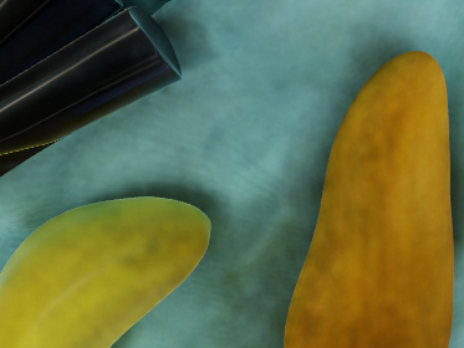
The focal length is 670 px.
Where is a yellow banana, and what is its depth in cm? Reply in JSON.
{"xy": [102, 259], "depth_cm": 13.2}
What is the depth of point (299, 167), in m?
0.145
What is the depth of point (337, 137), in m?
0.134
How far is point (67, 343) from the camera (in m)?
0.137
